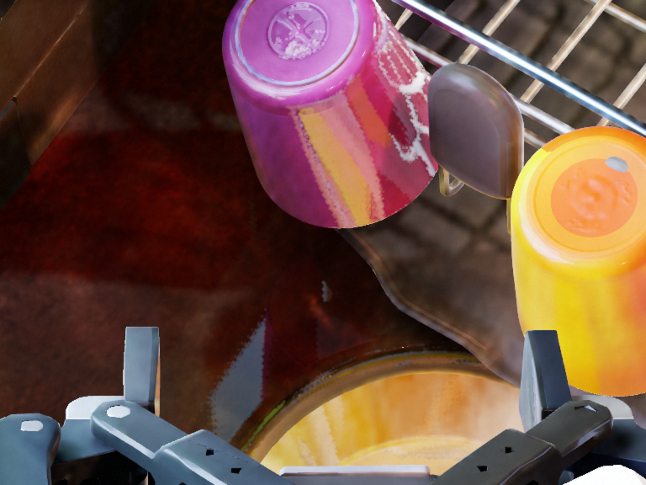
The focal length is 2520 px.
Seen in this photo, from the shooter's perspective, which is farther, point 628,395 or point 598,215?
point 628,395

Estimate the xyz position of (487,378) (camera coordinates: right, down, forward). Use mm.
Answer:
(64, 53, 987)

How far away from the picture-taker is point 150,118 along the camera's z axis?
40.80 inches

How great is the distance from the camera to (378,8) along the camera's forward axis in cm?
87.8

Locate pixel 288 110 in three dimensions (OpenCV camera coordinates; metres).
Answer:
(-0.012, -0.045, 0.868)

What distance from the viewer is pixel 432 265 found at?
0.97 metres

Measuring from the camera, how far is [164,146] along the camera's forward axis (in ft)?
3.38

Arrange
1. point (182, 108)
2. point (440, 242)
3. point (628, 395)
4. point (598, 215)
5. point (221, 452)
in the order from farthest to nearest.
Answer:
point (182, 108) → point (440, 242) → point (628, 395) → point (598, 215) → point (221, 452)

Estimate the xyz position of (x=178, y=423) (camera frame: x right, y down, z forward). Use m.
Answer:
(-0.055, 0.069, 0.960)

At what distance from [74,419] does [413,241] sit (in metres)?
0.45

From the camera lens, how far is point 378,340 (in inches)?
38.45

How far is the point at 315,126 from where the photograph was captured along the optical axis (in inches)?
34.46

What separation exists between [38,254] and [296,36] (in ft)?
0.60

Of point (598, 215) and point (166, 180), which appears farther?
point (166, 180)

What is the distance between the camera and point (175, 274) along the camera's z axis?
3.267 feet

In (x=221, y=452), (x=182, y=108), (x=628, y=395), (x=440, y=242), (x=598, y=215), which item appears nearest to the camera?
(x=221, y=452)

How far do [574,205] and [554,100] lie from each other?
0.17 meters

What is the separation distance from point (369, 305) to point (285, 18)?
0.15 m

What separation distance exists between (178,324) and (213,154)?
81mm

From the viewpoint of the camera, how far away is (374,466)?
20.21 inches

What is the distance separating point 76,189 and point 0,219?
0.03m

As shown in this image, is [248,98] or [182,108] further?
[182,108]

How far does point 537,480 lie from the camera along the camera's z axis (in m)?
0.51
